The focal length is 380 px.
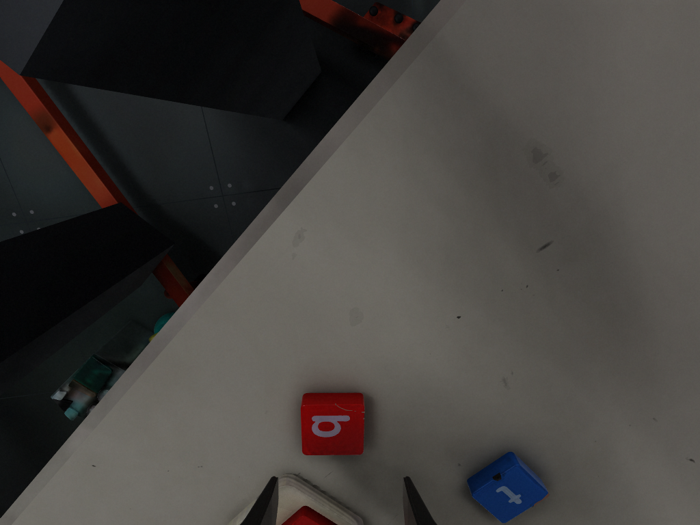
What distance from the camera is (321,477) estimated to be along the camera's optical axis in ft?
0.70

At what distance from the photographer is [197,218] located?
3.152 feet

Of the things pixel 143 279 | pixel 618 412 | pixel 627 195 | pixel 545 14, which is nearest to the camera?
pixel 545 14

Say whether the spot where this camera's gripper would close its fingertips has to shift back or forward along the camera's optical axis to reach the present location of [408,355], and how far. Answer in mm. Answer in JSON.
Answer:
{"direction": "forward", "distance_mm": 22}

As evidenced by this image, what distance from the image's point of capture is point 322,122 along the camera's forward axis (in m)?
0.89

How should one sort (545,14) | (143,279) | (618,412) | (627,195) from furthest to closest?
(143,279), (618,412), (627,195), (545,14)

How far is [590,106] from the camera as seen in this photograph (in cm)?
15.2

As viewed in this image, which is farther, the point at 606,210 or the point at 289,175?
the point at 289,175

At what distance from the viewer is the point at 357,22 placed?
0.73 metres

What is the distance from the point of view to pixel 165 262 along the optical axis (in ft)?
2.92

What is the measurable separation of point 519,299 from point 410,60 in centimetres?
11.5

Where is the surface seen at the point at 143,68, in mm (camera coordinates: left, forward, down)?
(128, 236, -121)

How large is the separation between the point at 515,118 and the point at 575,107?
0.95 inches

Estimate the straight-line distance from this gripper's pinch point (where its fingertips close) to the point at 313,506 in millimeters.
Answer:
57

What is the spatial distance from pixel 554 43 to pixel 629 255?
0.323 feet

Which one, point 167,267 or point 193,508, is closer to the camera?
point 193,508

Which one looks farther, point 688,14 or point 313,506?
point 313,506

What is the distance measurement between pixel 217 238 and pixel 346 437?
872 mm

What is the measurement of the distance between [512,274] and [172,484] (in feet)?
0.70

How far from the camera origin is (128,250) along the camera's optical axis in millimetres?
726

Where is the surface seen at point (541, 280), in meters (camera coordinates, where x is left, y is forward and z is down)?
(-0.089, 0.176, 0.008)

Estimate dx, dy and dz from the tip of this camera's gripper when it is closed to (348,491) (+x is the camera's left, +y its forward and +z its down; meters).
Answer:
(-0.003, 0.051, 0.032)

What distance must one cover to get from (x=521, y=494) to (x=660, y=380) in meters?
0.09

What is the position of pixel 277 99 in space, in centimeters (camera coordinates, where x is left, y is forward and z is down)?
(12.6, 66.4, -28.5)

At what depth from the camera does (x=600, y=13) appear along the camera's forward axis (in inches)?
5.55

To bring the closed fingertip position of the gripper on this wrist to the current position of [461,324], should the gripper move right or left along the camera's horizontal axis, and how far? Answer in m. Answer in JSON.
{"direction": "right", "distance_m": 0.057}

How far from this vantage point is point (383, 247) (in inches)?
6.64
